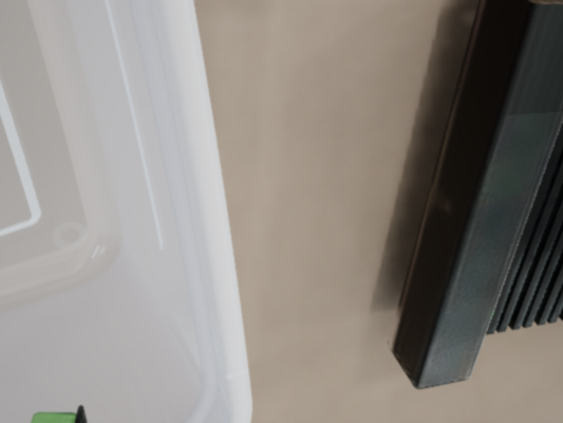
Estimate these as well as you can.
Input: What's nearer the camera in this picture, the spot at pixel column 522, row 402 or the spot at pixel column 344, row 59? Answer in JSON.
Output: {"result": "spot at pixel column 344, row 59"}
Input: what depth is the spot at pixel column 455, row 144 at
Use centimetres. No need to be exact. Answer in JSON.
Output: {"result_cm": 28}
Input: Can you tell if the spot at pixel column 293, row 61 is closer to the camera than the spot at pixel column 336, row 244? Answer in JSON.
Output: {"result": true}
Input: What's the z-distance of the spot at pixel column 409, row 116 from the camera (centimetres)? No need to be exact. Answer in JSON.
Output: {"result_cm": 31}
Input: How far is the spot at pixel column 237, row 185 from me, looking through this camera (centimetres)? No need to be exact. Answer in JSON.
Output: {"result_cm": 30}
